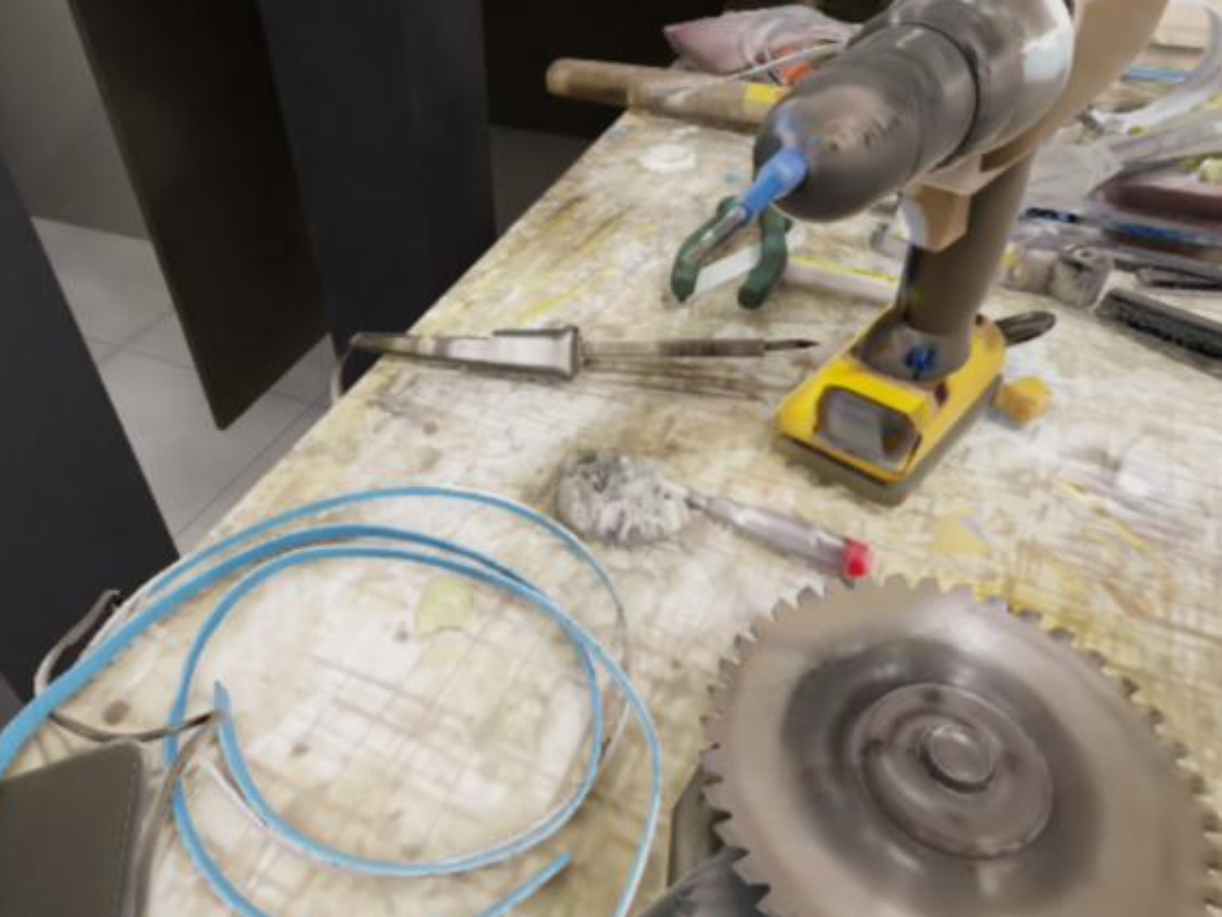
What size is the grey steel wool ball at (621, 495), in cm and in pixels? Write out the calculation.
True span ≈ 5.4 cm
Endpoints: (551, 495), (680, 495)
Apparent span = 680 - 551 = 129 px
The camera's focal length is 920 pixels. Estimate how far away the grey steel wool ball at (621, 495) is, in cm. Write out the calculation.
Distance = focal length * true span / apparent span = 920 * 5.4 / 129 = 38.5 cm
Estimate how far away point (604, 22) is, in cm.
146.5
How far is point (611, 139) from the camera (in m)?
0.672
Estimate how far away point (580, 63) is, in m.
0.721
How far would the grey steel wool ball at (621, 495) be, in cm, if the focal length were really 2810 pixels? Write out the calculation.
Distance = focal length * true span / apparent span = 2810 * 5.4 / 129 = 117.6 cm
